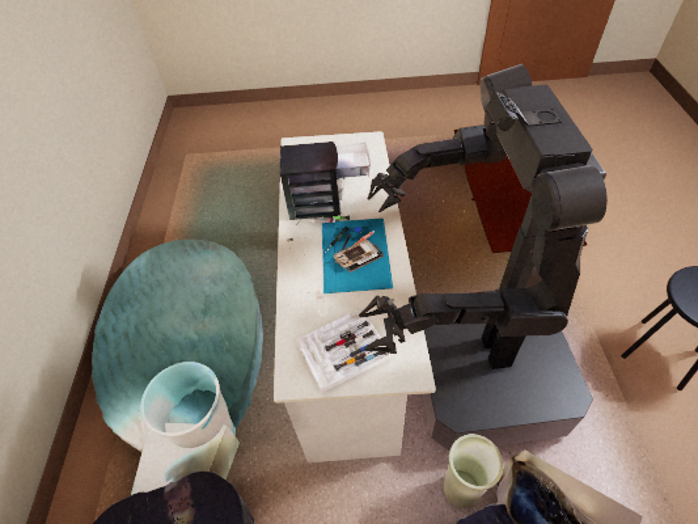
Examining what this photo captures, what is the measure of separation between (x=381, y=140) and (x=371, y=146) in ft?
0.189

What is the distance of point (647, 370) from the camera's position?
2098 millimetres

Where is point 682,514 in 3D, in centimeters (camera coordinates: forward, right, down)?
(173.8, 123.9, 93.5)

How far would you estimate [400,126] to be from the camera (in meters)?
3.331

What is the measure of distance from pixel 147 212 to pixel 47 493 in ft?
5.246

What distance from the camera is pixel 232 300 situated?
7.267 feet

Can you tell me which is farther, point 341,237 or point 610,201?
point 610,201

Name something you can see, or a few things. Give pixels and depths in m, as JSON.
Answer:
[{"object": "phone back cover", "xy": [363, 252], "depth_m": 1.643}, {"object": "white tool tray", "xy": [326, 333], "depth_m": 1.441}, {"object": "round yellow-green bin", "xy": [465, 469], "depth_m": 1.849}]

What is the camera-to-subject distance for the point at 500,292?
119.4 cm

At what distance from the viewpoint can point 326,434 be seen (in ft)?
5.503

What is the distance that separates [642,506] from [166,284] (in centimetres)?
220.7

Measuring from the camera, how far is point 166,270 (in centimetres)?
236.4

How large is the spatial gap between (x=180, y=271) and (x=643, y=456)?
2200 millimetres

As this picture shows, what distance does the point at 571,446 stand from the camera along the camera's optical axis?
6.265ft

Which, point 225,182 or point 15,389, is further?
point 225,182

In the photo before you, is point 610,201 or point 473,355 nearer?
point 473,355

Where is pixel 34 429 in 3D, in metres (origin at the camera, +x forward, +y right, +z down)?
(1.829, -1.214, 0.645)

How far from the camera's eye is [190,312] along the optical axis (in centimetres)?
217.5
